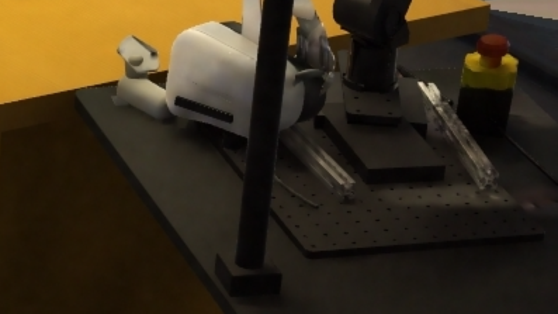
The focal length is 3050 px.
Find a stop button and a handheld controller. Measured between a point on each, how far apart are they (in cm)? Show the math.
Stop button: at (488, 92), depth ≈ 382.0 cm
Handheld controller: at (134, 49), depth ≈ 384.6 cm
Gap in the image plane ≈ 44.6 cm
Depth gap = 384.6 - 382.0 = 2.6 cm
Total distance = √(gap in the image plane² + depth gap²) = √(44.6² + 2.6²) = 44.7 cm
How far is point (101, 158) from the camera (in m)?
4.04
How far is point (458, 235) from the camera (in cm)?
355.0
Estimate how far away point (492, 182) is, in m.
3.67
